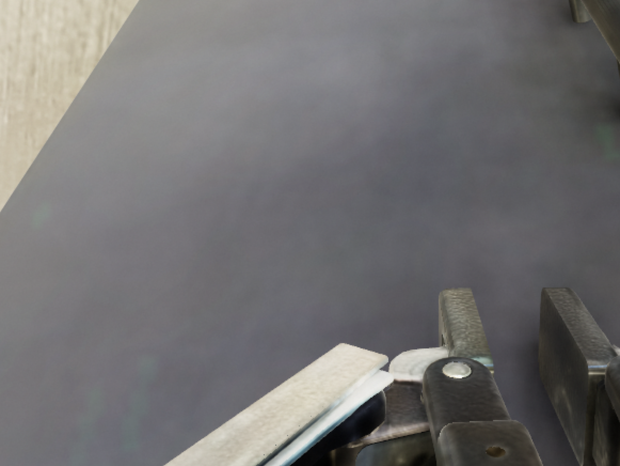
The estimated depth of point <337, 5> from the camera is 15.3 inches.
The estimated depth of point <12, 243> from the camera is 12.4 inches.
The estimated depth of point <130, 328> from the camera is 9.5 inches.
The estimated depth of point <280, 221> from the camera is 10.1 inches.
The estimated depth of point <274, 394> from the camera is 4.4 inches.
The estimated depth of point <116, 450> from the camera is 8.1 inches.
